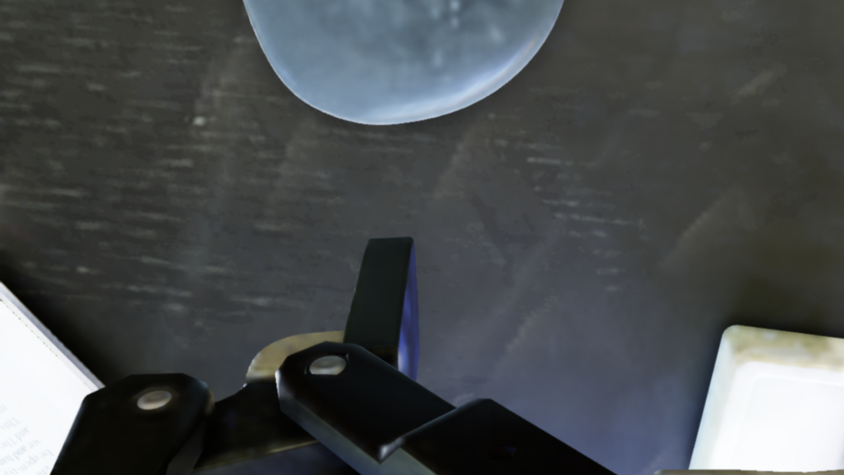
Question: sideways and vertical correction to aim the gripper at point [445, 366]? A rough figure will do.
Answer: 4 cm left / 7 cm down

Question: Do we move right or left to line up with point [213, 126]?
Answer: Left

Question: Where is point [118, 4] relative to my fingertips, in my own frame? A rough figure will do.
Answer: 12 cm left / 3 cm up / 8 cm forward

Question: What's the camera's distance to point [213, 126]? A rough figure will do.
Answer: Roughly 25 cm

Question: What is the projected distance from the fingertips to point [445, 366] along the approach direction? A rough figure will do.
Answer: Roughly 8 cm

